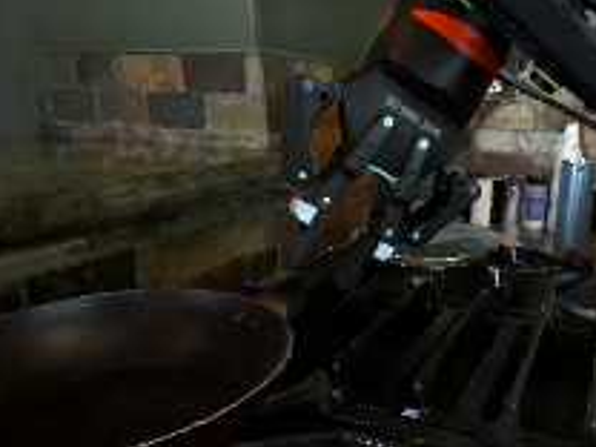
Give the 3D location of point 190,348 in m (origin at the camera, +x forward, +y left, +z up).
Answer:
(0.393, 0.067, -0.090)

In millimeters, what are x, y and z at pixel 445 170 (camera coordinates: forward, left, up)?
(325, -98, 34)

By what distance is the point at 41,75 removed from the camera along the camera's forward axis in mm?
922

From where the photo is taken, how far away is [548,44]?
22.2 centimetres

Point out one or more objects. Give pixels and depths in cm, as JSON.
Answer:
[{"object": "can", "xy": [583, 181], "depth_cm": 74.9}, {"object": "pan", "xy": [144, 356], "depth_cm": 39.4}]

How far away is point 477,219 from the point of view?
3.245ft

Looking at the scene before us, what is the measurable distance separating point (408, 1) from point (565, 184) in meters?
0.61

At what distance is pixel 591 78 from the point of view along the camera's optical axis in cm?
22.9

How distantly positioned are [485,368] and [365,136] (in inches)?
8.84

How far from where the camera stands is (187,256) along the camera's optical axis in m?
0.61

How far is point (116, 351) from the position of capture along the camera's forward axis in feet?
1.30

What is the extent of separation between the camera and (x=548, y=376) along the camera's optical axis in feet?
1.38

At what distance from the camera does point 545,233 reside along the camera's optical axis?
0.92 m
